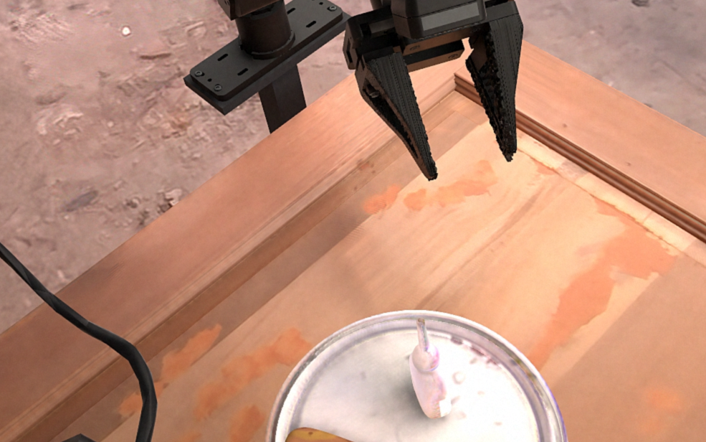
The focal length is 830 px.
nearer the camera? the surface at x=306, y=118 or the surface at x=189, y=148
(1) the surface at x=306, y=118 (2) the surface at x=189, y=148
1
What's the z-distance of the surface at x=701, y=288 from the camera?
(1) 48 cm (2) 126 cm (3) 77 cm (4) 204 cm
3
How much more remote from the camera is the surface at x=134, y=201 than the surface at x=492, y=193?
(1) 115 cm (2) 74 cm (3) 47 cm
1
